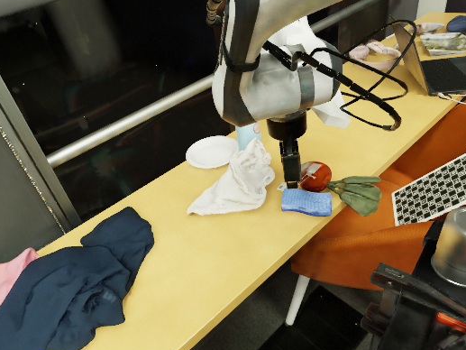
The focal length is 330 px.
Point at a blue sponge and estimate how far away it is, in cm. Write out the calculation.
Position in the image: (301, 204)
Edges: (281, 199), (331, 205)
Span in the image = √((331 - 281)² + (205 - 199)²) = 50 px
Real span ≈ 11.1 cm
Distance = focal length · real span / span in the image = 330 · 11.1 / 50 = 73.3 cm
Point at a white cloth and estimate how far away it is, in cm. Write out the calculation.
Position in the image: (249, 191)
Edges: (221, 175), (259, 207)
Span in the image = √((259 - 221)² + (207 - 175)²) = 50 px
Real span ≈ 13.1 cm
Distance = focal length · real span / span in the image = 330 · 13.1 / 50 = 86.5 cm
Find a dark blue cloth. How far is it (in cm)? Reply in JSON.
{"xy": [54, 285], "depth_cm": 66.0}
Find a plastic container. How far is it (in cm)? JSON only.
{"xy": [441, 41], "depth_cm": 132.3}
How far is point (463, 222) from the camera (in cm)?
37.9
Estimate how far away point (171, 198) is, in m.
0.913
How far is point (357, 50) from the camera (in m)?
1.380
